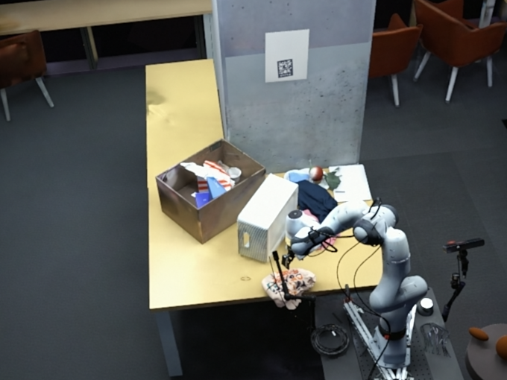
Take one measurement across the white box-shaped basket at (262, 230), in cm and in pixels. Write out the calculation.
Physical size ≈ 44.5 cm
Edge pixels: (249, 256), (281, 178)
Size in pixels = √((281 - 249)² + (256 - 178)²) = 84 px
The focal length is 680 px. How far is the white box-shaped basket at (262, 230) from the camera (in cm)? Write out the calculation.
Distance = focal length · physical size / size in pixels = 680 · 44.5 / 84 = 360.2 cm
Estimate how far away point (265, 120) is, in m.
3.734
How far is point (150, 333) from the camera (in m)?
4.226
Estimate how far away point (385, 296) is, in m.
2.802
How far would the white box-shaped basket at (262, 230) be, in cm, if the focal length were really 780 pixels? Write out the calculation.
Distance = focal length · physical size / size in pixels = 780 · 44.5 / 84 = 413.2 cm
